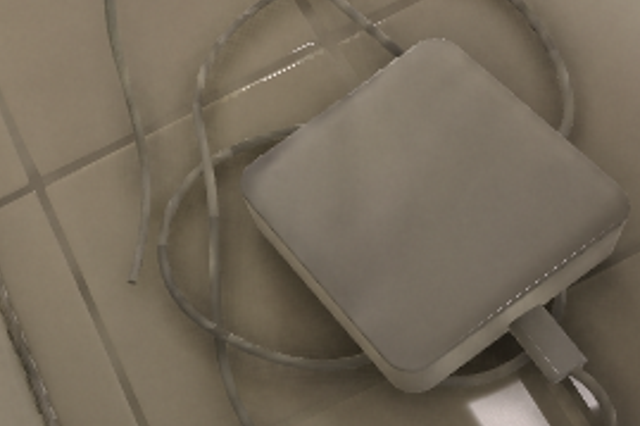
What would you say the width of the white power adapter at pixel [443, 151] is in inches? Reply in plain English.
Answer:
The white power adapter at pixel [443, 151]: about 3.8 inches.
